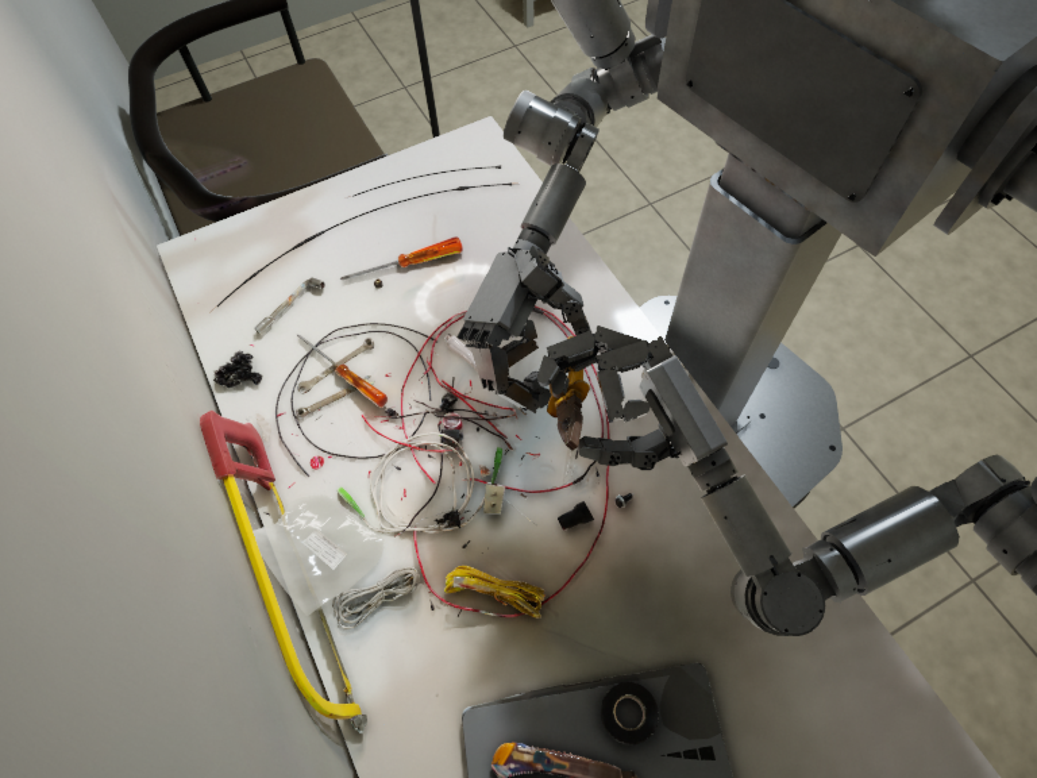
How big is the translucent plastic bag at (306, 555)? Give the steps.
Real size ~ 13.1 cm
Edges: (276, 578), (355, 519)
Size in pixels = sqrt((355 - 276)**2 + (578 - 519)**2) = 99 px
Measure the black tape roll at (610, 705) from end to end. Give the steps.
Real size ~ 6.8 cm
Edges: (609, 734), (650, 693)
Size in pixels = sqrt((650 - 609)**2 + (734 - 693)**2) = 58 px
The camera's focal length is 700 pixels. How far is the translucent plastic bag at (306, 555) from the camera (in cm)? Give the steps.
Distance from the camera = focal length * real size / size in pixels = 700 * 13.1 / 99 = 92.6 cm
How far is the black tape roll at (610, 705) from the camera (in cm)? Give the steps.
Distance from the camera = focal length * real size / size in pixels = 700 * 6.8 / 58 = 82.1 cm
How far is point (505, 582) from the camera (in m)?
0.903
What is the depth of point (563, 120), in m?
0.871
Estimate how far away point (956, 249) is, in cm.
211.2
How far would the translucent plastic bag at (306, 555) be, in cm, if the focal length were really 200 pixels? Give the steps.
Distance from the camera = focal length * real size / size in pixels = 200 * 13.1 / 99 = 26.5 cm
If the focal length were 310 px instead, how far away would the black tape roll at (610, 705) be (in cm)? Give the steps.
Distance from the camera = focal length * real size / size in pixels = 310 * 6.8 / 58 = 36.3 cm
